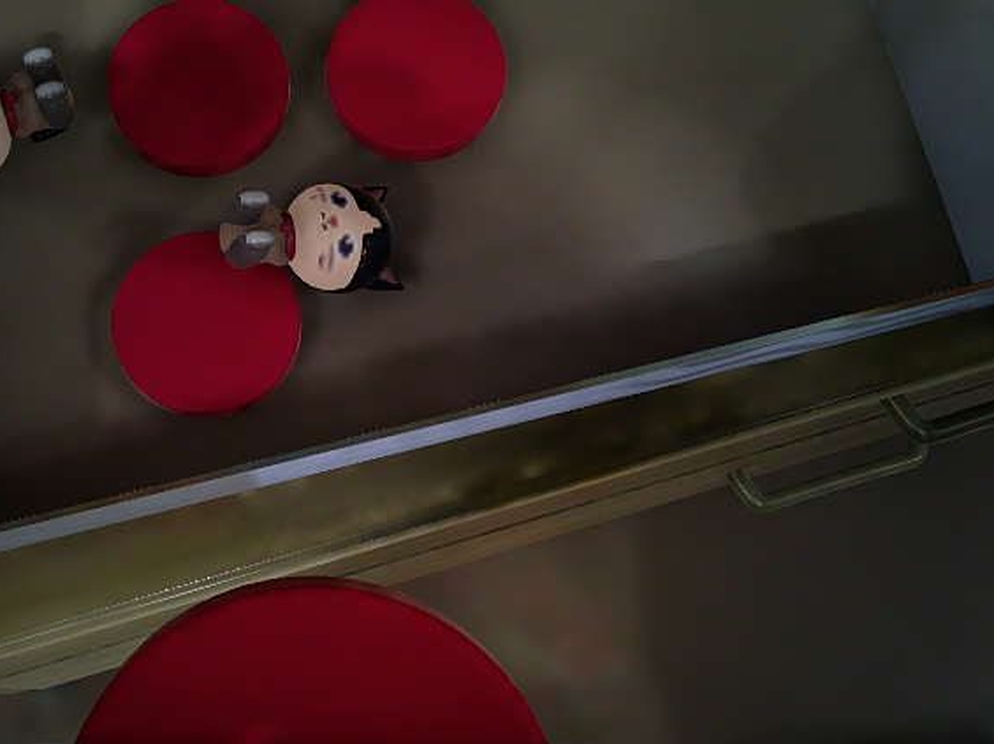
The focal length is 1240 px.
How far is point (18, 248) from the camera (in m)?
0.30
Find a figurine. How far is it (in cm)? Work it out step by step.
Pixel: (321, 250)
Opposite edges: (218, 245), (393, 235)
Span in pixels = sqrt((393 - 218)^2 + (245 - 235)^2) = 175 px
True span: about 4.1 cm
Distance = focal length * true span / span in pixels = 1240 * 4.1 / 175 = 29.1 cm
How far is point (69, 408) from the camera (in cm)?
29.5
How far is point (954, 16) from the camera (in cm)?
29.3
